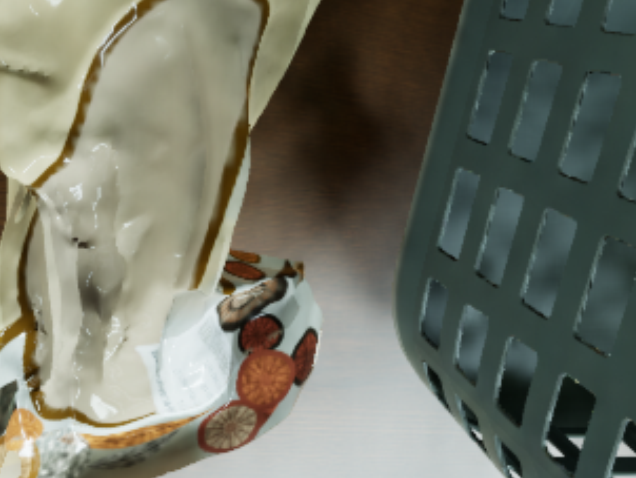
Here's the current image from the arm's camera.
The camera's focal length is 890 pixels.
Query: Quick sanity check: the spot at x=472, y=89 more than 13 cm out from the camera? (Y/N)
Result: Y.
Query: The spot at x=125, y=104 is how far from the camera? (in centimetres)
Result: Maybe 21.7 cm.
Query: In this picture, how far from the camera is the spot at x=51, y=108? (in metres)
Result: Roughly 0.208 m.
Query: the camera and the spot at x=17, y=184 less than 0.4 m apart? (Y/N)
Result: Y.
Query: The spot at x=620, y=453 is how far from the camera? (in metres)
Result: Roughly 0.430 m.
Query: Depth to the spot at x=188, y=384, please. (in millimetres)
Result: Roughly 240 mm from the viewpoint.
